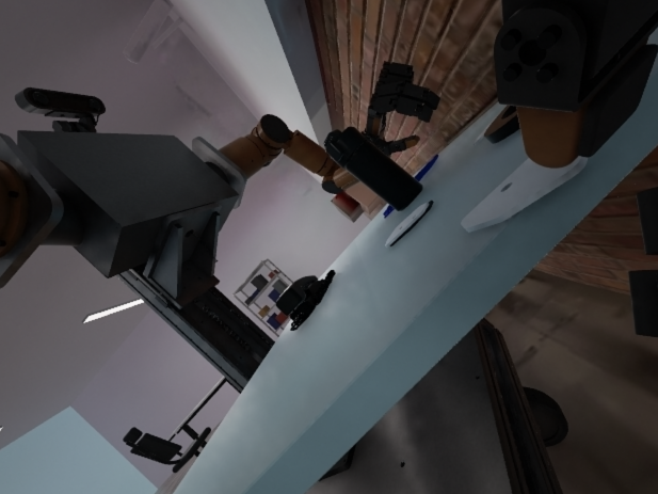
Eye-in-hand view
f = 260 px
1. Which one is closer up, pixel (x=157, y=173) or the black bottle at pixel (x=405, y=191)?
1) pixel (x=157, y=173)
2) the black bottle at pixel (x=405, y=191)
2) the black bottle at pixel (x=405, y=191)
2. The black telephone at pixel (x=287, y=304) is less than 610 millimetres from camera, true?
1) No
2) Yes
2) Yes
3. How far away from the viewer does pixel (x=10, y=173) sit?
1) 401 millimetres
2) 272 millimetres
1) 401 millimetres
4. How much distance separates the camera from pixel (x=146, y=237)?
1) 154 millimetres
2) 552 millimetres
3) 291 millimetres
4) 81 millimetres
2) 552 millimetres
